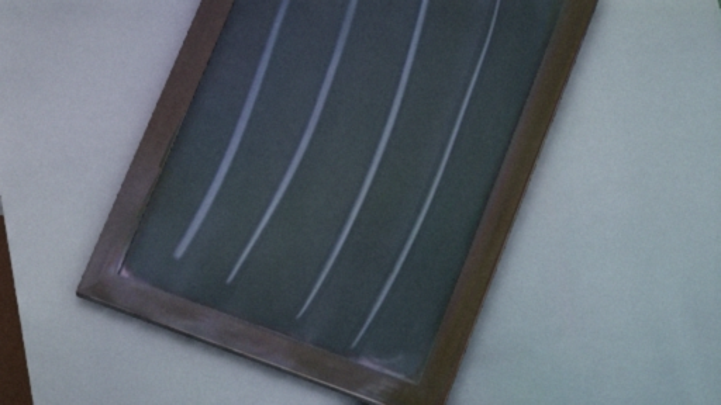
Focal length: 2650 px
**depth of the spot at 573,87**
approximately 2.14 meters

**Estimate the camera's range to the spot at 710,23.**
approximately 2.16 meters

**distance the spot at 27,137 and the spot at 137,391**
approximately 0.23 meters

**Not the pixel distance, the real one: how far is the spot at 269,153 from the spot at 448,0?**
approximately 0.20 meters

